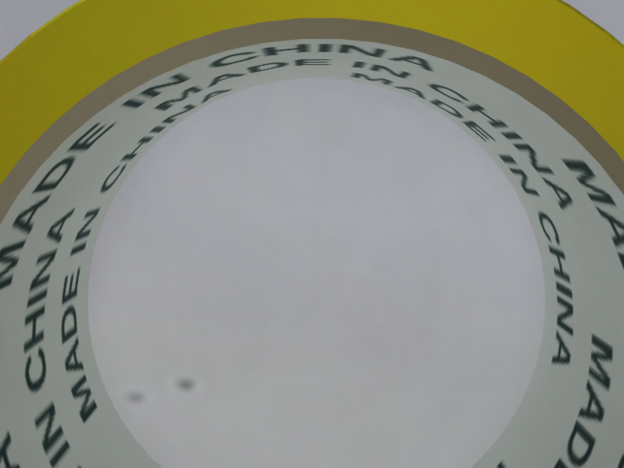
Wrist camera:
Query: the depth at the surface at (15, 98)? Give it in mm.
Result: 74 mm or so.
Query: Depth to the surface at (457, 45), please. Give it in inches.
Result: Roughly 2.9 in.
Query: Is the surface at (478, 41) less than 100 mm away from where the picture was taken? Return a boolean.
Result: true
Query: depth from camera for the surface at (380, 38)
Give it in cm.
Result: The surface at (380, 38) sits about 7.3 cm away.
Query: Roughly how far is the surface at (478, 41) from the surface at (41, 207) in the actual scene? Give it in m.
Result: It comes to 0.052 m.
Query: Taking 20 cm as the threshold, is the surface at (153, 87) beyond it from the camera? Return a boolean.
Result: false
